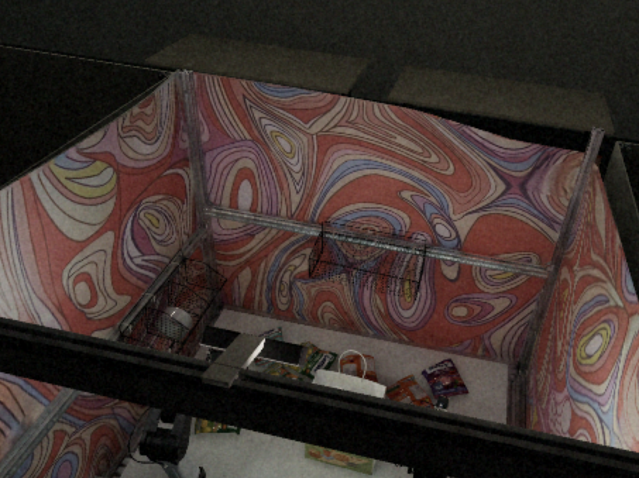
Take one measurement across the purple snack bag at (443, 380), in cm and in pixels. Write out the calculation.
Real size ≈ 12.5 cm
Endpoints: (435, 365), (452, 395)
Apparent size = √((452 − 435)² + (395 − 365)²) = 34 px
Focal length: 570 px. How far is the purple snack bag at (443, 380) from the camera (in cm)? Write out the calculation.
Depth = focal length × real size ÷ apparent size = 570 × 12.5 ÷ 34 = 209.6 cm
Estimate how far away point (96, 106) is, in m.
1.830
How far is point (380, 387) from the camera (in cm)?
162.9
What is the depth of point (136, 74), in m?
1.735
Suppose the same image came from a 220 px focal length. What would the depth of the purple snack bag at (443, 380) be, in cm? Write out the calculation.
Depth = focal length × real size ÷ apparent size = 220 × 12.5 ÷ 34 = 80.9 cm
